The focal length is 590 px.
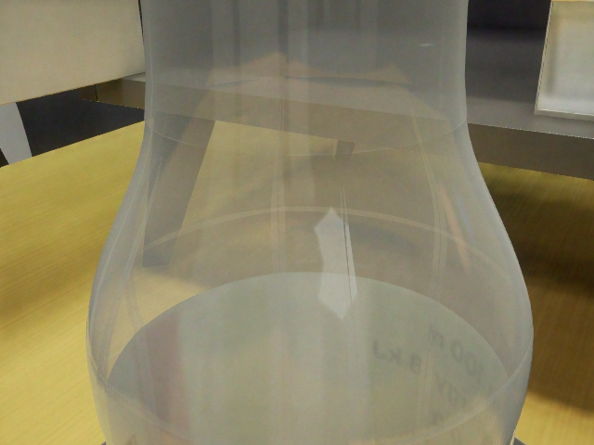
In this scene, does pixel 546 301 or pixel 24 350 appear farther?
pixel 546 301

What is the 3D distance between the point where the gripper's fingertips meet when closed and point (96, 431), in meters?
0.196

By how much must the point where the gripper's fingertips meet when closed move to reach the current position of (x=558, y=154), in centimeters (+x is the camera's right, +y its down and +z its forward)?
(9.7, -6.7, 11.5)

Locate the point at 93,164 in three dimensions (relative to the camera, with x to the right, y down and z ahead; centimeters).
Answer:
(-21.4, -6.1, 61.7)

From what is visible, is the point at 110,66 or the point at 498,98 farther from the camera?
the point at 110,66

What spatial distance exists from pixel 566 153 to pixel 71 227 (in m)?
0.382

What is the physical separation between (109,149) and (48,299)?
32.1cm

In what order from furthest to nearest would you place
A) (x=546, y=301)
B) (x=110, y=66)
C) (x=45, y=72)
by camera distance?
(x=546, y=301) > (x=110, y=66) > (x=45, y=72)

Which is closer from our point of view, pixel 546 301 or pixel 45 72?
pixel 45 72

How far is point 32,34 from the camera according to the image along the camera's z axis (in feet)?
0.923

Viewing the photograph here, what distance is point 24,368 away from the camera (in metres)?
0.313

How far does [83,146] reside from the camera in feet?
2.215

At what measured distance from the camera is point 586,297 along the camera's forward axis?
1.196ft

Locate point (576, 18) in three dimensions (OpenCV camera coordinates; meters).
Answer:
(0.107, -0.078, 0.225)

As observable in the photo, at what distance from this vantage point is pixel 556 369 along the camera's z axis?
0.994 feet

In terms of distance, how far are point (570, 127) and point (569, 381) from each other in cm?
13.8

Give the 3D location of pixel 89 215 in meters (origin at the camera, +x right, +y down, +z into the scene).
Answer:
(-0.175, -0.006, 0.496)

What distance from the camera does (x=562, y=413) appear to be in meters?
0.275

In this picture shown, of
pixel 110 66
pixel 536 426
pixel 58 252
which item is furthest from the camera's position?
pixel 58 252

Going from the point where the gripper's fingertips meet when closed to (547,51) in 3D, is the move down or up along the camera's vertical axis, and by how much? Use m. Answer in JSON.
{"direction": "up", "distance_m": 0.110}

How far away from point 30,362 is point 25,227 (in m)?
0.191

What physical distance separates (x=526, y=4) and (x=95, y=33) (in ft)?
1.152

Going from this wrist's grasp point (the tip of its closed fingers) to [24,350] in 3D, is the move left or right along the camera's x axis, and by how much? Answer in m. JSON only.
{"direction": "left", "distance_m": 0.154}

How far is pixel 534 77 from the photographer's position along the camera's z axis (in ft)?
1.031

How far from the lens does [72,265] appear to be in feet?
1.366

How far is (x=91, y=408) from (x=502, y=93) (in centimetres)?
25.0

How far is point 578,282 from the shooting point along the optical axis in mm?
381
